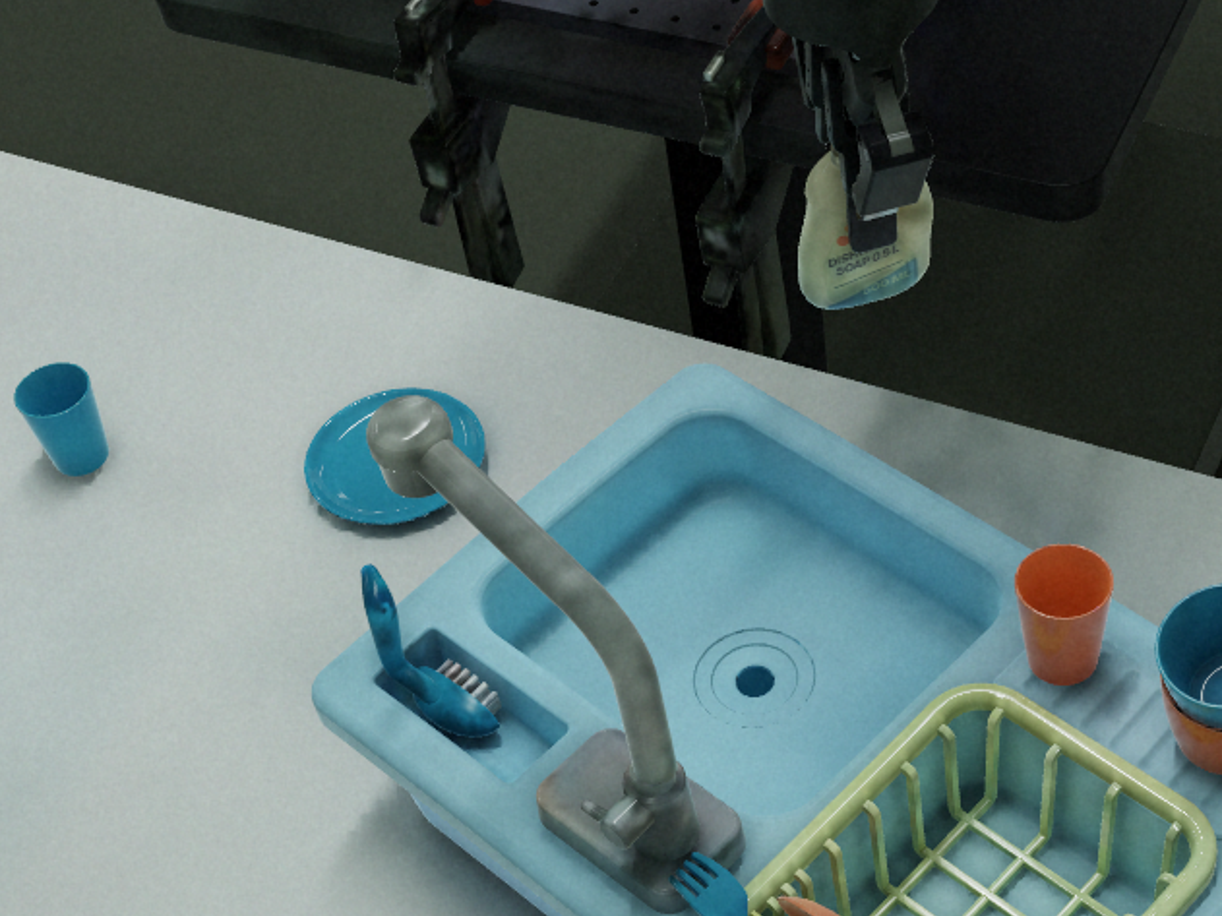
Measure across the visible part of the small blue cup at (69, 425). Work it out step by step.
Physical size ≈ 6.3 cm
Edge pixels: (40, 367), (92, 471)
Apparent size = √((92 - 40)² + (471 - 367)²) = 116 px
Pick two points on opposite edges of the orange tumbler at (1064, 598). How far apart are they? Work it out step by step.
Physical size ≈ 6.2 cm
Edge pixels: (1064, 544), (1064, 685)
Apparent size = 685 - 544 = 141 px
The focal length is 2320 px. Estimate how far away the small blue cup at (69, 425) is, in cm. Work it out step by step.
Distance from the camera = focal length · physical size / apparent size = 2320 · 6.3 / 116 = 126.0 cm
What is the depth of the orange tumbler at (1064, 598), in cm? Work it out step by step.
Distance from the camera = focal length · physical size / apparent size = 2320 · 6.2 / 141 = 102.0 cm
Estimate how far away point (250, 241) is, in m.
1.39
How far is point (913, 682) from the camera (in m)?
1.08
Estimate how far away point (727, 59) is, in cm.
122.1
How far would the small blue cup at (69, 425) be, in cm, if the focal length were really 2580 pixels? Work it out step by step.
Distance from the camera = focal length · physical size / apparent size = 2580 · 6.3 / 116 = 140.1 cm
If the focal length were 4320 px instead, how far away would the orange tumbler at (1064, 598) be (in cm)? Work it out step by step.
Distance from the camera = focal length · physical size / apparent size = 4320 · 6.2 / 141 = 190.0 cm
